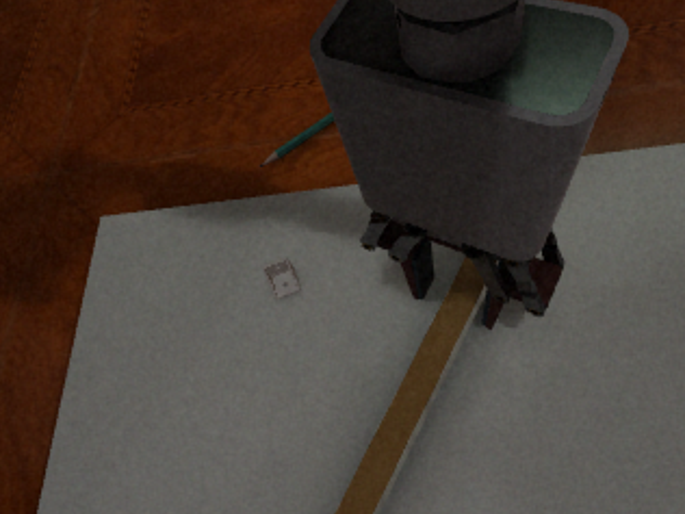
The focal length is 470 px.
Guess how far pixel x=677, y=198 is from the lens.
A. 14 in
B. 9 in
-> A
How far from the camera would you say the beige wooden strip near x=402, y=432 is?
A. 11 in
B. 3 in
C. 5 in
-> A
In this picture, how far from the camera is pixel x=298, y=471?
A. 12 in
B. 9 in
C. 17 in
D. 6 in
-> A
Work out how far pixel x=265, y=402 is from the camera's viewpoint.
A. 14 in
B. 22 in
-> A
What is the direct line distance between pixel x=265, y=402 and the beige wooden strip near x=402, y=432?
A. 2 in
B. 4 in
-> B
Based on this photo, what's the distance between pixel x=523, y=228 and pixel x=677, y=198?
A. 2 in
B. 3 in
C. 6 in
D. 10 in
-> D
